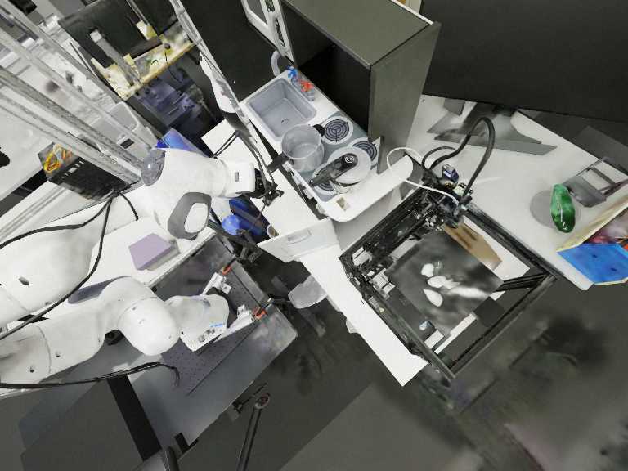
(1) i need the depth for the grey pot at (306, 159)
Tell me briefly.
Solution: Approximately 2.4 feet.
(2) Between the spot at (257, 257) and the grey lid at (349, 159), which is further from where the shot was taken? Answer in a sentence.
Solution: The spot at (257, 257) is the more distant one.
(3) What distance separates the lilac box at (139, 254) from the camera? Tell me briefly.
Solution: Around 4.9 feet.
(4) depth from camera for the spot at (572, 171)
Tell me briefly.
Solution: Roughly 2.2 feet.
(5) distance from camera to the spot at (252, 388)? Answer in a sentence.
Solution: Its depth is about 6.3 feet.
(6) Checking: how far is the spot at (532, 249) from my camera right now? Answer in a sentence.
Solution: It's roughly 2.1 feet from the lens.
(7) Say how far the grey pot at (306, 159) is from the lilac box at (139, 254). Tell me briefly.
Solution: ~4.5 feet
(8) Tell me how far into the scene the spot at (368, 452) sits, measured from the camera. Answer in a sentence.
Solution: The spot at (368, 452) sits about 5.5 feet away.
